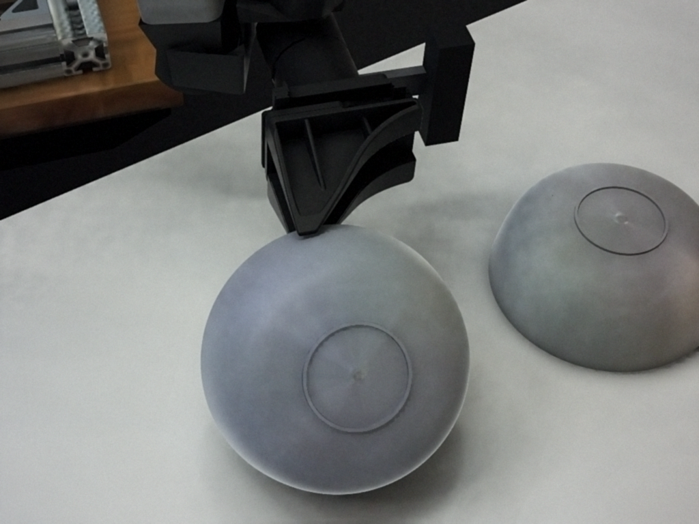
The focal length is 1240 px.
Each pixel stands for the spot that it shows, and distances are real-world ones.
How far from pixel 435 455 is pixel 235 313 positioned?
0.18 m

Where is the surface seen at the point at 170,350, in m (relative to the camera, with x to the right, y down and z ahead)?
(-0.124, 0.061, 0.862)

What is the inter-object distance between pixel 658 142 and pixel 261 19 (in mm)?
365

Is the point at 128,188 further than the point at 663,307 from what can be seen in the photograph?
Yes

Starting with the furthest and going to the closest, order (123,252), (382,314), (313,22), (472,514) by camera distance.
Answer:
(123,252), (313,22), (472,514), (382,314)

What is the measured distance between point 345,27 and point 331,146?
1.47m

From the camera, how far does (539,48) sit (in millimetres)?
1086

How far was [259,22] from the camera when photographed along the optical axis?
34.67 inches

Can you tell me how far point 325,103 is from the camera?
2.600 ft

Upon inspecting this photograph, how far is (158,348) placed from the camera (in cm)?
86.3

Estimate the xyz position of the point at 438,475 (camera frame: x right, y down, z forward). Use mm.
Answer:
(58, 139, 806)

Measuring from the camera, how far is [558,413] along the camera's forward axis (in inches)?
33.09

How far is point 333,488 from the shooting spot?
746mm

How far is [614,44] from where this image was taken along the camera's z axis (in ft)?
3.59

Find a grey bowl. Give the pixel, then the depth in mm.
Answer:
(320, 382), 721 mm

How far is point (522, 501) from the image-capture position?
0.80 metres

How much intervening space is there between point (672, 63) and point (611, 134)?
0.11 meters

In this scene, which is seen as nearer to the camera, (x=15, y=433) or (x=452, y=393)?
(x=452, y=393)
